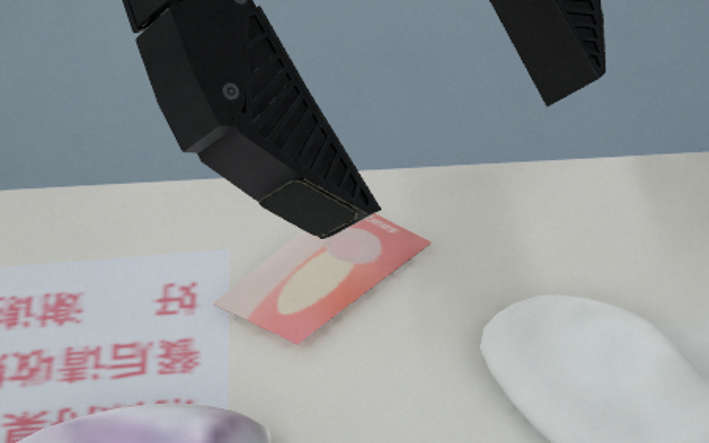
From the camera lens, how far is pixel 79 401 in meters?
0.590

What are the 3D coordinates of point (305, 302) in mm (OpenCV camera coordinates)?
(-18, 30, 617)

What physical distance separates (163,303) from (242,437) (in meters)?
0.098

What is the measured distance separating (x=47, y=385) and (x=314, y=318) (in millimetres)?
98

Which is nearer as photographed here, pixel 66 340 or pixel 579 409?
pixel 579 409

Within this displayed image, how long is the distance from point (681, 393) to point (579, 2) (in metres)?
0.144

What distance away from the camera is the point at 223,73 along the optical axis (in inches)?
17.29

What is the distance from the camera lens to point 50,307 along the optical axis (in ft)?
2.067

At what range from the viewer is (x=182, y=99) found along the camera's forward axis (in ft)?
1.456

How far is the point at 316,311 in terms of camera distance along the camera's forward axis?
615mm

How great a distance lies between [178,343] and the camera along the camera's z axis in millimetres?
612

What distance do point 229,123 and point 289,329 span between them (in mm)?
186

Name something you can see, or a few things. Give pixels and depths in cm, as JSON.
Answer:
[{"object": "small red packet", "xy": [331, 277], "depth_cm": 62.6}]

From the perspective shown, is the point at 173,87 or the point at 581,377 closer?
the point at 173,87

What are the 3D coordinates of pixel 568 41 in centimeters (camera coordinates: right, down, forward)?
(6.5, -5.5, 50.3)

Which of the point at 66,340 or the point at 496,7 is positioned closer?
the point at 496,7

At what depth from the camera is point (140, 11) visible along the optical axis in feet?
1.482

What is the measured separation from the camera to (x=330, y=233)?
0.466 m
